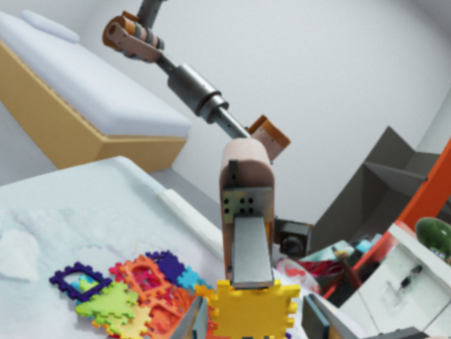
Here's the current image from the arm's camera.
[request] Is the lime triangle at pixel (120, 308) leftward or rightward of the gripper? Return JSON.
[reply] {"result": "left"}
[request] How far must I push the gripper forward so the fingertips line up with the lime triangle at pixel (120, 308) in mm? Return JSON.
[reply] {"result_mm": 55}
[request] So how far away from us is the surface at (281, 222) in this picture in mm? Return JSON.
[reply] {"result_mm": 227}
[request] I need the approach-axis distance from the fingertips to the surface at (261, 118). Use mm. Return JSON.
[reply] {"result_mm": 247}
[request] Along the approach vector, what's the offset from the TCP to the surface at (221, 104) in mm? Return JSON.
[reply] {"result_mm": 254}
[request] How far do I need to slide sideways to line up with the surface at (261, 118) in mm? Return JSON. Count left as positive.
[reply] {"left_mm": -26}
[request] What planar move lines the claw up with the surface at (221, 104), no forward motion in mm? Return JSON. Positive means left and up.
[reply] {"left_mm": 39, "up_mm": 229}
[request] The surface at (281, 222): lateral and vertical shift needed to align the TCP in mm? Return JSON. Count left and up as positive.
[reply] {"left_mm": -28, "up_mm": 50}
